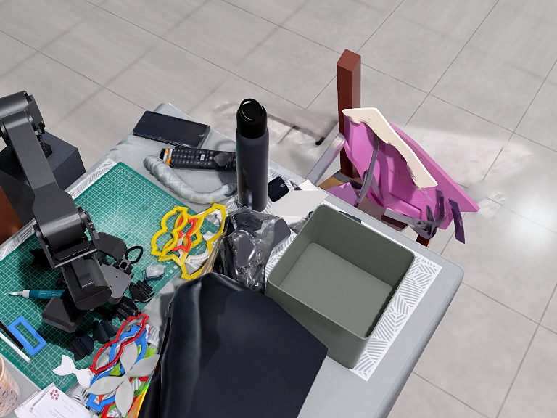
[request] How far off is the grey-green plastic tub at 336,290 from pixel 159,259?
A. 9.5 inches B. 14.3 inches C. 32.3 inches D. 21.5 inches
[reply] B
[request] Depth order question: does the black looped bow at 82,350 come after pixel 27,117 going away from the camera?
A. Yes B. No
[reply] A
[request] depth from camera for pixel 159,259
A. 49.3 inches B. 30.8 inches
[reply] A
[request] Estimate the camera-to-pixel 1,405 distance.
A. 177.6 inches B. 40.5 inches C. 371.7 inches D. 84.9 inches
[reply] B
